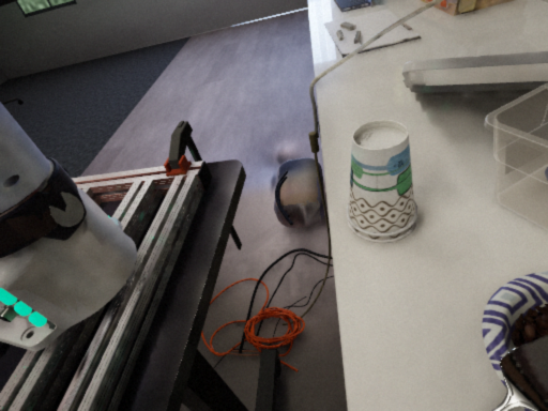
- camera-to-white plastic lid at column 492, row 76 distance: 534mm
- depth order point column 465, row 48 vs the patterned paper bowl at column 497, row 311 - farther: Point column 465, row 48
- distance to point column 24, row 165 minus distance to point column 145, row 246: -156mm
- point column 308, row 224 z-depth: 1586mm
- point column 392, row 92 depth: 686mm
